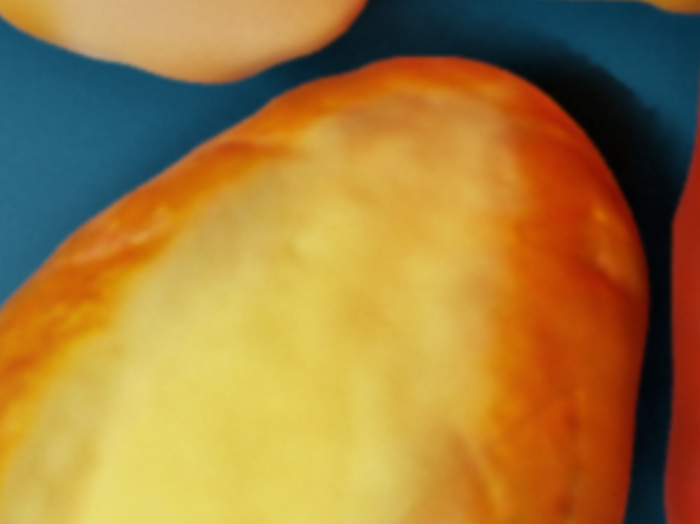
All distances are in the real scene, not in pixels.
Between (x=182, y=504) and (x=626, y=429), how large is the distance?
2.69 inches

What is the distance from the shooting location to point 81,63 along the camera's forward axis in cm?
29.5

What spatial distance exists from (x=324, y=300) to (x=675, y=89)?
8.6 cm

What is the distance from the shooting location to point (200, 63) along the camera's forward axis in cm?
26.3

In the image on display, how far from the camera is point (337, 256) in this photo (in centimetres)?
24.0

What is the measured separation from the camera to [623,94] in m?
0.285

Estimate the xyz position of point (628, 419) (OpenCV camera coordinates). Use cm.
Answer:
(4.3, 2.5, 24.6)

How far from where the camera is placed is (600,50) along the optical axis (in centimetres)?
28.6

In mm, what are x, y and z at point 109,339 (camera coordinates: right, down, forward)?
(-35, 12, 242)

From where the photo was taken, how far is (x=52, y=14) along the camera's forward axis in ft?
0.872

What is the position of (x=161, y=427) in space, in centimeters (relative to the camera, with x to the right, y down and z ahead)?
(-2.7, 2.4, 23.5)

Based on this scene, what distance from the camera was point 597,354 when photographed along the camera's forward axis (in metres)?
0.242

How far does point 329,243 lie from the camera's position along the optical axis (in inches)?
9.50

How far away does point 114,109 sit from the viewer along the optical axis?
293 millimetres
